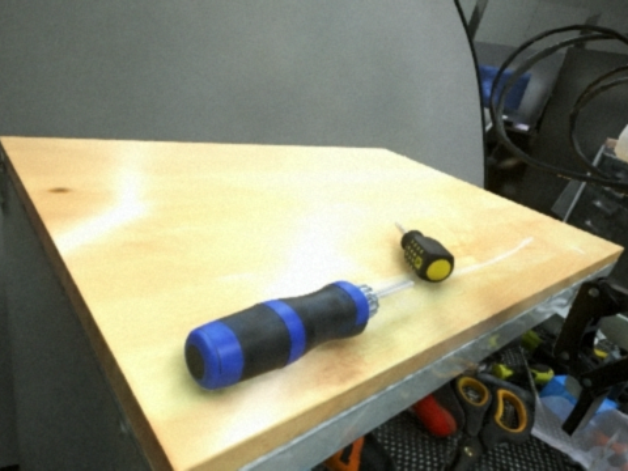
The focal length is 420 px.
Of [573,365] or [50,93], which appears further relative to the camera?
[50,93]

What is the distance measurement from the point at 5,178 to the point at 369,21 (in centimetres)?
77.9

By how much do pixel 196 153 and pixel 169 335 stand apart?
0.38 m

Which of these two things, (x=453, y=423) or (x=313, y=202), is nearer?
(x=453, y=423)

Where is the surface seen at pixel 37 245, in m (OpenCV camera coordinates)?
(-0.223, 0.008, 0.318)

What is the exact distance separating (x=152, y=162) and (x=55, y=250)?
227 millimetres

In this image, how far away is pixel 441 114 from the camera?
3.621 ft

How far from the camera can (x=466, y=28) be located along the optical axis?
1.06 metres

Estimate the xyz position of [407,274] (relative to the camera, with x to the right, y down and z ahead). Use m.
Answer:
(0.083, 0.035, 0.386)

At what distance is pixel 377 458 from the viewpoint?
0.30 m

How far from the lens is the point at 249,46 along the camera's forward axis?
800 millimetres

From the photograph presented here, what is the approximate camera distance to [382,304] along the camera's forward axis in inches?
12.85

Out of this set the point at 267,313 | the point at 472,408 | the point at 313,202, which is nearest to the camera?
the point at 267,313

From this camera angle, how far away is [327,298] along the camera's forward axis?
0.823ft

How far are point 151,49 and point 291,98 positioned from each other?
0.29 m

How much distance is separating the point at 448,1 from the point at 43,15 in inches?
33.68

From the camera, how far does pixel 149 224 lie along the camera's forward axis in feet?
1.13

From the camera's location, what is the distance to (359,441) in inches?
12.06

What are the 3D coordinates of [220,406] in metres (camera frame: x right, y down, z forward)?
(-0.046, 0.083, 0.199)

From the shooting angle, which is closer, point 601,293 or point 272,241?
point 601,293

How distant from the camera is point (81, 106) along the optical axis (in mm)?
705

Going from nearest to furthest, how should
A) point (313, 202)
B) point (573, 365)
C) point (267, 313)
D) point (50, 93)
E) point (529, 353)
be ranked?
point (267, 313) < point (573, 365) < point (313, 202) < point (529, 353) < point (50, 93)

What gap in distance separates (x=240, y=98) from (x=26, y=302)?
0.57 meters
